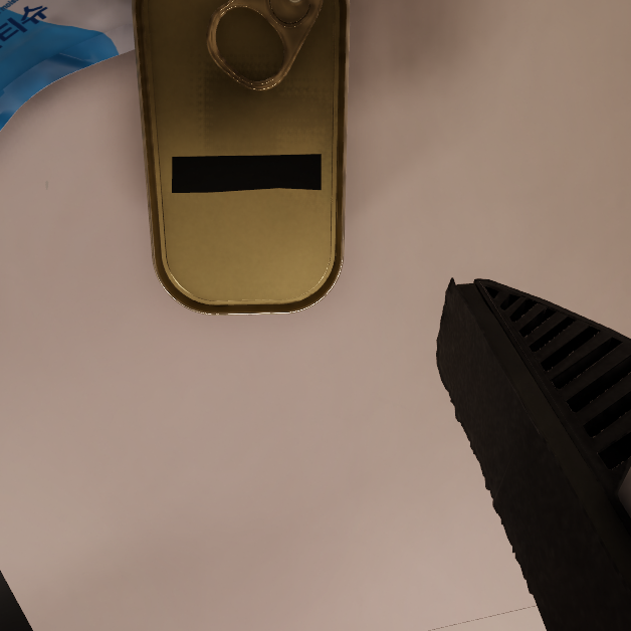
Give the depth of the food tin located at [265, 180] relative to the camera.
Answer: 16.9 cm
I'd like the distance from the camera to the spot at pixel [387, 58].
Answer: 20.6 cm
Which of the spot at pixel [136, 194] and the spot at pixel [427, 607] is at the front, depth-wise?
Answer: The spot at pixel [136, 194]
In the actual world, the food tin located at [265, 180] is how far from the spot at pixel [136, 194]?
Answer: 6.7 cm
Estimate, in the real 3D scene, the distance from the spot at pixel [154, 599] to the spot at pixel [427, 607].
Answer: 12.8 cm
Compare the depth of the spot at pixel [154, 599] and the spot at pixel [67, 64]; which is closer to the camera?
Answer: The spot at pixel [67, 64]
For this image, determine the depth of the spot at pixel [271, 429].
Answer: 24.7 cm
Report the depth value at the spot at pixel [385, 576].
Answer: 27.6 cm
